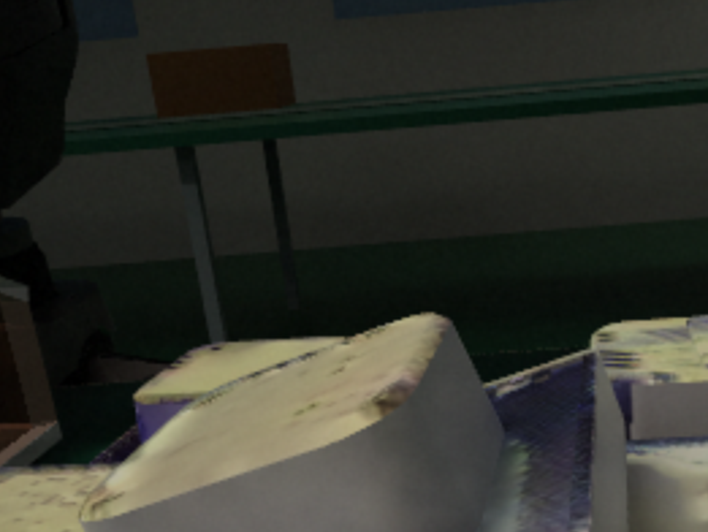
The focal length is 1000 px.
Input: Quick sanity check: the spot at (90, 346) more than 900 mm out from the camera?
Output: No.
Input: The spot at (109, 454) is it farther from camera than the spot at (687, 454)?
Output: Yes.
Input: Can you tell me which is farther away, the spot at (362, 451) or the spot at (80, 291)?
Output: The spot at (80, 291).
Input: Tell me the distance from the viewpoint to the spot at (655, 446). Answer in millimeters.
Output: 185 mm.
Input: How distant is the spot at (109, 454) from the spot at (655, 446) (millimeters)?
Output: 160 mm.
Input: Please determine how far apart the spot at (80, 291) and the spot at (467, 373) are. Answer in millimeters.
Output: 516 mm.
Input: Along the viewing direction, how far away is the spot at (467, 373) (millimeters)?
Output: 159 mm.
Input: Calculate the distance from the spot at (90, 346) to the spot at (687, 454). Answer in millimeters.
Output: 510 mm.
